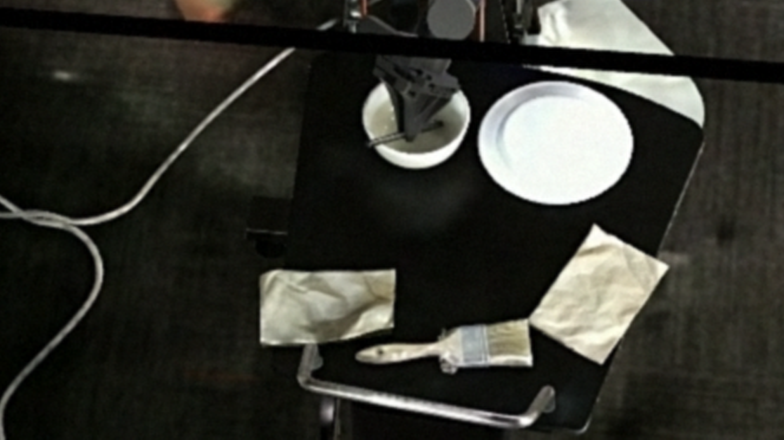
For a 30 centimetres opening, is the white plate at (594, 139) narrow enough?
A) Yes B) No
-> A)
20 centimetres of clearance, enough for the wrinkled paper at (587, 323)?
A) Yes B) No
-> A)
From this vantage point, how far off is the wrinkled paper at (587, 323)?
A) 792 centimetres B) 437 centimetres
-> B)
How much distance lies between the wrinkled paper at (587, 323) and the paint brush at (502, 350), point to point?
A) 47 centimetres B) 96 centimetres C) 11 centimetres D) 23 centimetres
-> C)
